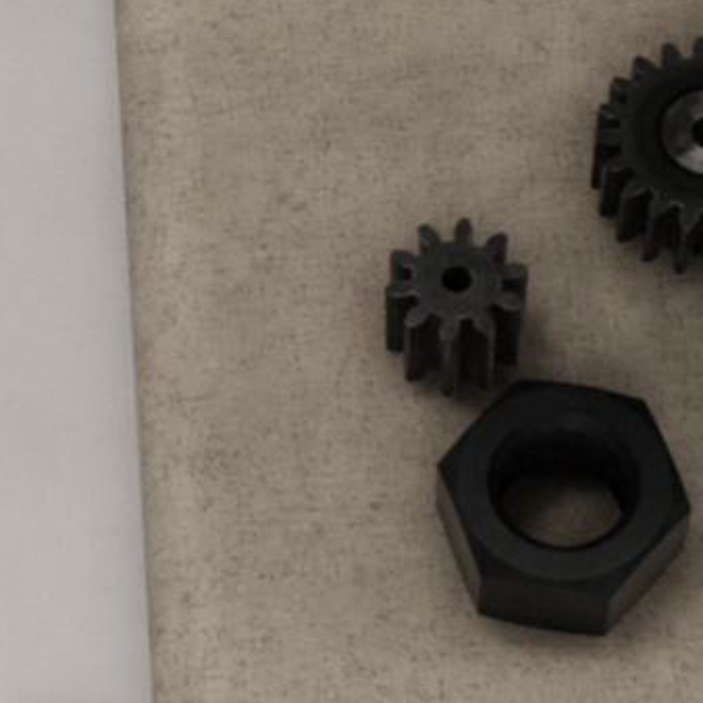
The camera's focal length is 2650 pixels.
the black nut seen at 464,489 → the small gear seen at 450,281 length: 2 inches
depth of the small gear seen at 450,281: 22 inches
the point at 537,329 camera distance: 23 inches
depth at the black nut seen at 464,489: 21 inches
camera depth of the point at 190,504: 22 inches
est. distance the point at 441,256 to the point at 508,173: 2 inches
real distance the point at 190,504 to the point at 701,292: 5 inches
